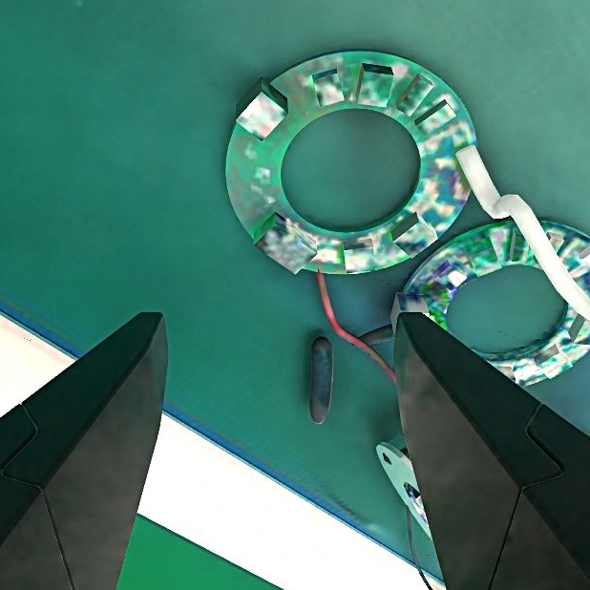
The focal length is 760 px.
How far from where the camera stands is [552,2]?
15.7 centimetres

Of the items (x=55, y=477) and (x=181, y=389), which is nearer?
(x=55, y=477)

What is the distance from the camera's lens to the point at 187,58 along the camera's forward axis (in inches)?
6.36

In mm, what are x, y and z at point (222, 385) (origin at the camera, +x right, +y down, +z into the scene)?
(-21, 26, 223)

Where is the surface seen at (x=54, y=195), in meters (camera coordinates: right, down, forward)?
(-0.057, -0.024, 0.181)

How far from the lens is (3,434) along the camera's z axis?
8.7 cm

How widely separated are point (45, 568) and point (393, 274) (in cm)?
13.5

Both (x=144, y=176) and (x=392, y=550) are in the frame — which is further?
(x=392, y=550)

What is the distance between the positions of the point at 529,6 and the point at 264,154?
0.064 meters

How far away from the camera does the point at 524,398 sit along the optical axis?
0.097 m

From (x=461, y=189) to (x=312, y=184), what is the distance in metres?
0.035

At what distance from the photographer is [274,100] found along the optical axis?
15.9cm

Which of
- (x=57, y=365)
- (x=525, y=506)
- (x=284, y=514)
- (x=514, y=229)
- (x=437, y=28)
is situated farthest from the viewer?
(x=284, y=514)

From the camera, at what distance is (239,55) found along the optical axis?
16.2 cm

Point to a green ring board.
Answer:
(247, 158)

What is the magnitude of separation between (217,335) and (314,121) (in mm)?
69

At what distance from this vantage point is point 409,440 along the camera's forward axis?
0.121 m

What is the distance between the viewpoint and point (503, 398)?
9.7cm
